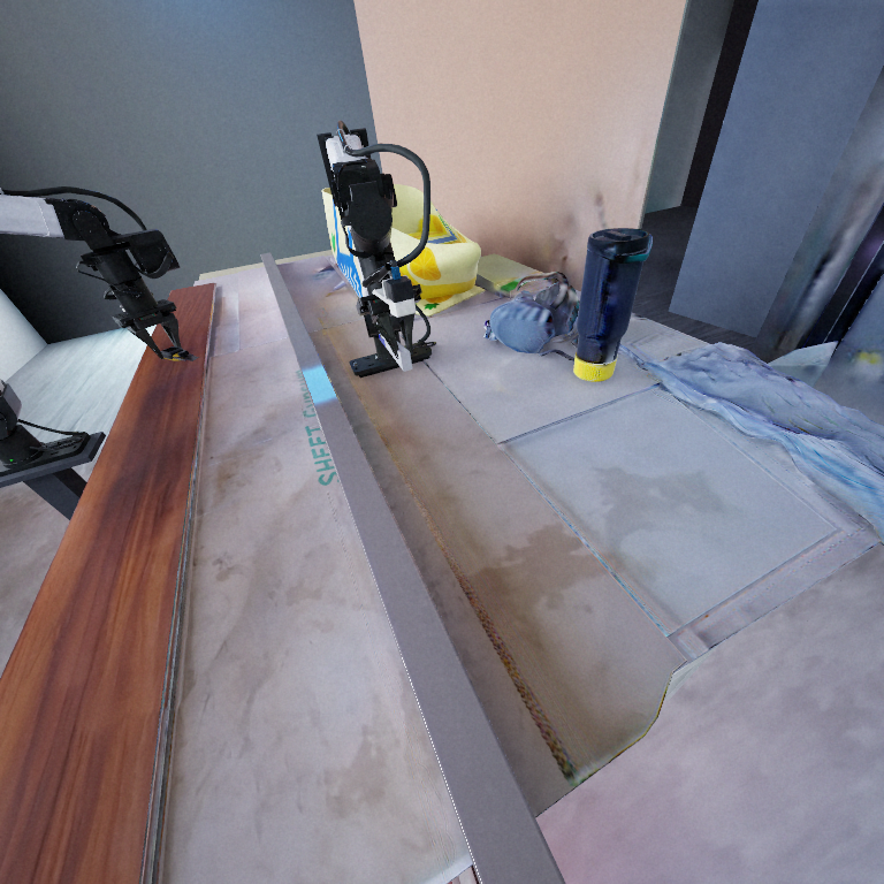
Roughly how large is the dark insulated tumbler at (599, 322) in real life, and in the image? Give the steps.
True size ≈ 22.8 cm
Opposite edges: (586, 380), (613, 262)
Size in the image = √((613 − 586)² + (380 − 262)²) = 121 px
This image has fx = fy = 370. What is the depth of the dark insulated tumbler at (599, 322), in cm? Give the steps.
Depth = focal length × true size / size in the image = 370 × 22.8 / 121 = 69.7 cm
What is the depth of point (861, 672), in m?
1.05
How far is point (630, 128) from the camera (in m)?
0.86
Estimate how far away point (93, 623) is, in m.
0.45
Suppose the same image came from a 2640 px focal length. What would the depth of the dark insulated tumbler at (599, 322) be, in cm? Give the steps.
Depth = focal length × true size / size in the image = 2640 × 22.8 / 121 = 497.5 cm
